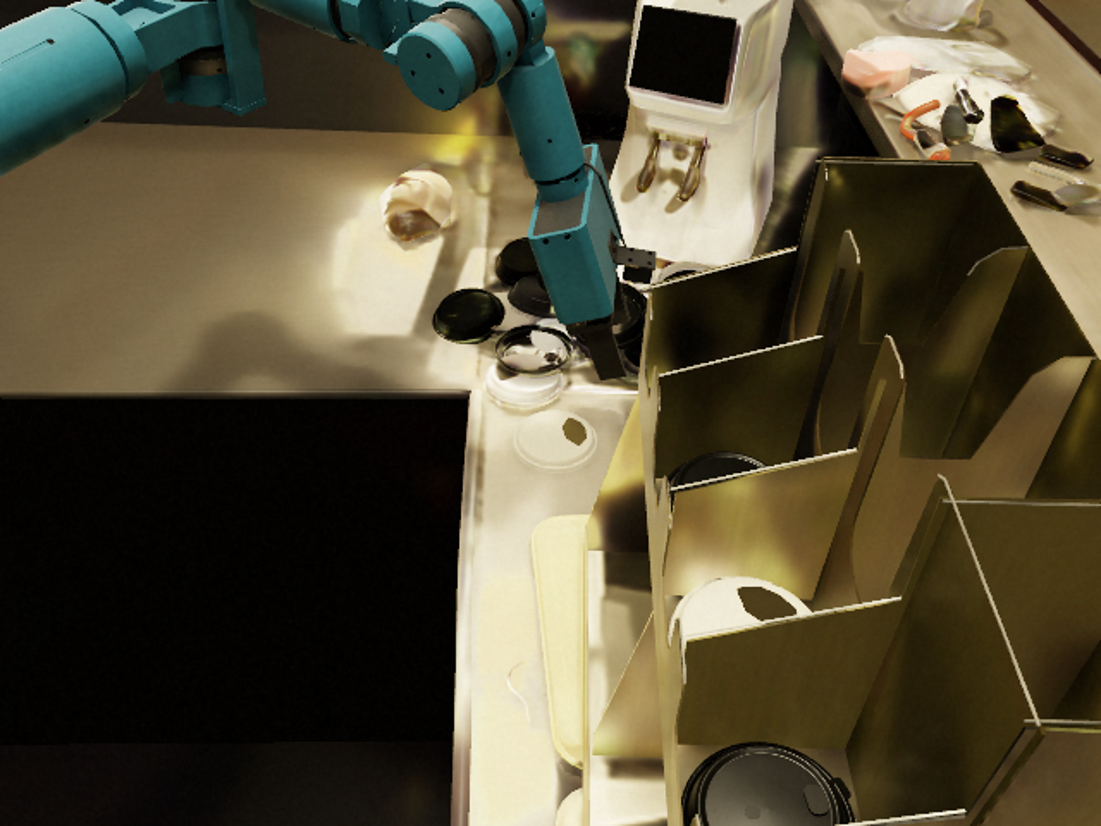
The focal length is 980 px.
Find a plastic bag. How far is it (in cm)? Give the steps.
Location: (995, 64)
Opposite edges: (860, 43), (1031, 65)
Size in pixels = sqrt((1031 - 860)^2 + (65 - 43)^2) = 172 px
True size ≈ 18.1 cm
Distance = focal length * true size / size in pixels = 980 * 18.1 / 172 = 103.1 cm
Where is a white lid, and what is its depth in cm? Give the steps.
Location: (542, 449)
Opposite edges: (512, 441), (598, 441)
Size in pixels = 598 - 512 = 86 px
True size ≈ 9.0 cm
Distance = focal length * true size / size in pixels = 980 * 9.0 / 86 = 102.6 cm
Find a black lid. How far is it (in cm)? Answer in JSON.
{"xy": [518, 295], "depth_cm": 118.3}
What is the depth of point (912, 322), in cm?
72.1
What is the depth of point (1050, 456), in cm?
53.0
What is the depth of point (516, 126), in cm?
73.8
